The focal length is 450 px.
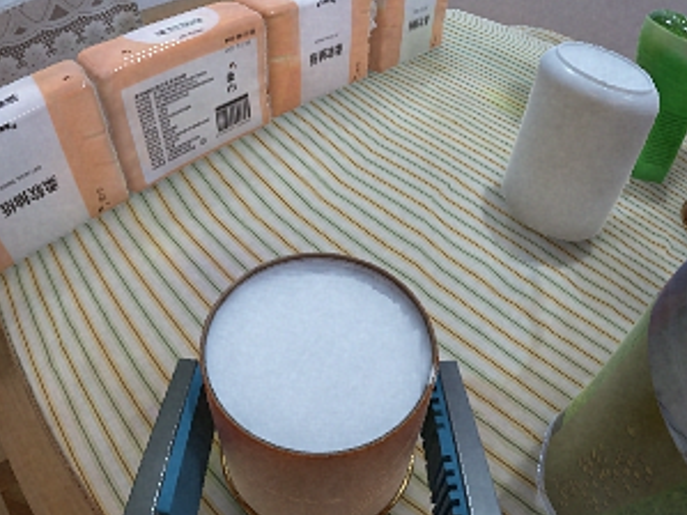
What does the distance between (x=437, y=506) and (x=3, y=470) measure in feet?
0.78

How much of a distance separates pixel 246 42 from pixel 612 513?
0.963 ft

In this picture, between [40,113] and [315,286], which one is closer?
[315,286]

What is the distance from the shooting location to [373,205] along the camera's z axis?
0.26 meters

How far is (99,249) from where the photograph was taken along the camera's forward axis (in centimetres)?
22.5

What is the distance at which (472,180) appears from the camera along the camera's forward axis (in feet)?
0.91

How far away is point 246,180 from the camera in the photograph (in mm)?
267

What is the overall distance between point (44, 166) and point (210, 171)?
0.350ft

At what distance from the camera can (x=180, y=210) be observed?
24.8 centimetres

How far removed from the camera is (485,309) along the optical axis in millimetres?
212

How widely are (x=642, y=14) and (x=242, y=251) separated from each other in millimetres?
989

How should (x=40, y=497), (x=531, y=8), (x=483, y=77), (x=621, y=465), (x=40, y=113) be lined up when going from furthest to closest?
(x=531, y=8), (x=483, y=77), (x=40, y=113), (x=40, y=497), (x=621, y=465)

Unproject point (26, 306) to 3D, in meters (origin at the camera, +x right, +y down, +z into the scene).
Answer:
(-0.167, 0.032, 0.195)

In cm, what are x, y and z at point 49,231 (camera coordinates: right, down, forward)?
(-16.8, -1.0, 21.7)

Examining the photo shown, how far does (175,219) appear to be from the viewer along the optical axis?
243 mm

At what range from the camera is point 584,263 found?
0.762ft

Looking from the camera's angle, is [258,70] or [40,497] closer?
[40,497]

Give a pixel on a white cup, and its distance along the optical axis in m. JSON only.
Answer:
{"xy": [582, 171], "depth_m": 0.206}
